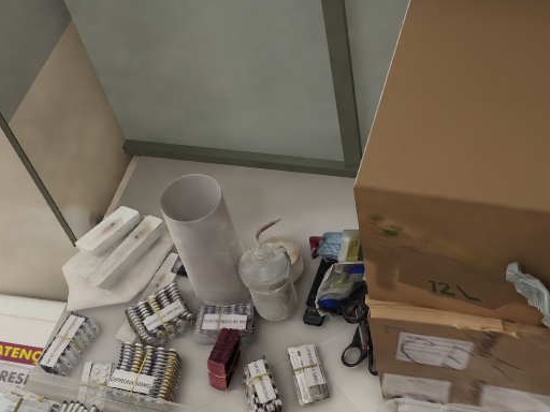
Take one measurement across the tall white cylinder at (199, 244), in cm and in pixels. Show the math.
Actual size ≈ 9.2 cm
Opposite edges: (178, 253), (236, 230)
Size in pixels = √((236 - 178)² + (253 - 230)²) = 62 px
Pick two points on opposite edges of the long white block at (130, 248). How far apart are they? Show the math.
Actual size ≈ 15.4 cm
Opposite edges: (96, 286), (159, 218)
Size in pixels = √((159 - 96)² + (286 - 218)²) = 93 px
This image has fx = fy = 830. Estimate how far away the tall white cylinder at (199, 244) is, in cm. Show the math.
Depth = focal length × actual size / size in pixels = 830 × 9.2 / 62 = 123.2 cm
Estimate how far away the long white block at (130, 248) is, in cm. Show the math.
Depth = focal length × actual size / size in pixels = 830 × 15.4 / 93 = 137.4 cm
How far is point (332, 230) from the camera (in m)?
1.424
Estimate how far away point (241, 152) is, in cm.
151.7
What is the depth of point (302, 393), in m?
1.235
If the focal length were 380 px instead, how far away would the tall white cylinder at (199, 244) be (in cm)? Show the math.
Depth = focal length × actual size / size in pixels = 380 × 9.2 / 62 = 56.4 cm
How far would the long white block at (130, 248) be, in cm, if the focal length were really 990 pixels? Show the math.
Depth = focal length × actual size / size in pixels = 990 × 15.4 / 93 = 163.9 cm
